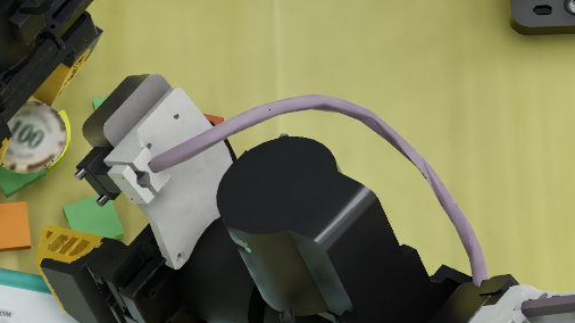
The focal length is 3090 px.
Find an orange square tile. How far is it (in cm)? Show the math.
Position in the image: (14, 231)
Endpoints: (2, 203), (6, 251)
Apparent size = sqrt((6 - 2)**2 + (251 - 203)**2) = 48 px
Physical size ~ 2.7 cm
Depth = focal length * physical size / apparent size = 3090 * 2.7 / 48 = 173.8 cm
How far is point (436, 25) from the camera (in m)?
1.678
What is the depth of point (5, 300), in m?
1.567
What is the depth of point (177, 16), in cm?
167.8
